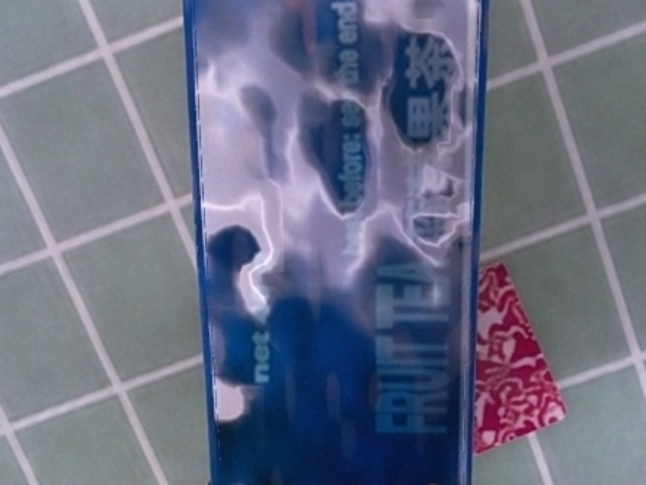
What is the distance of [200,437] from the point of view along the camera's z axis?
0.275 meters

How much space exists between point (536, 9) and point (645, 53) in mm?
34

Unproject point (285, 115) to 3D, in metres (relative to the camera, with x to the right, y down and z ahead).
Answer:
(-0.006, -0.021, 0.143)

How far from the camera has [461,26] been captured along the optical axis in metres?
0.138

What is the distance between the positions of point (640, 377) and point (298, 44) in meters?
0.179

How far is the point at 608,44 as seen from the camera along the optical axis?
0.794 ft

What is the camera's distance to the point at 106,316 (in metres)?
0.266

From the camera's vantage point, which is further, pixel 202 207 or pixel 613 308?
pixel 613 308

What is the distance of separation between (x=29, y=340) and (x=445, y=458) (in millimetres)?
159

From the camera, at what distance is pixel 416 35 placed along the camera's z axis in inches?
5.46

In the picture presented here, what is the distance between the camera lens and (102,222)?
0.259 meters

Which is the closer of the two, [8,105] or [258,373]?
[258,373]

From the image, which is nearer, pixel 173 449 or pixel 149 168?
pixel 149 168

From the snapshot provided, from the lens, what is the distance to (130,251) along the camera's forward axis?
0.261 m

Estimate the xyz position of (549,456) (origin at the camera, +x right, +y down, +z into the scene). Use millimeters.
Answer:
(72, 68, 274)

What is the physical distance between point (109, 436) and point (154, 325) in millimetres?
40

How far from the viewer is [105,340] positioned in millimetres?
268
